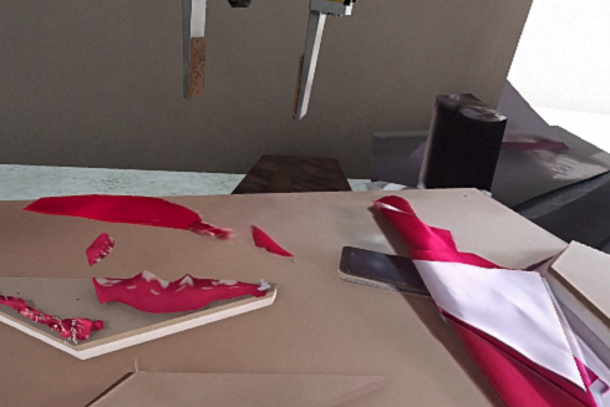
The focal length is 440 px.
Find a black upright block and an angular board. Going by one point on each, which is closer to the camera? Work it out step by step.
Black upright block: at (453, 147), depth ≈ 168.6 cm
Angular board: at (97, 325), depth ≈ 39.3 cm
Depths: 39.3 < 168.6
Closer: angular board
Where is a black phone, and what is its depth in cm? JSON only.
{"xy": [402, 273], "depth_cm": 58.8}
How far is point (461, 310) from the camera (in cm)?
50.6
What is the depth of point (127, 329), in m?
0.41
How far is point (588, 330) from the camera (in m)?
0.52
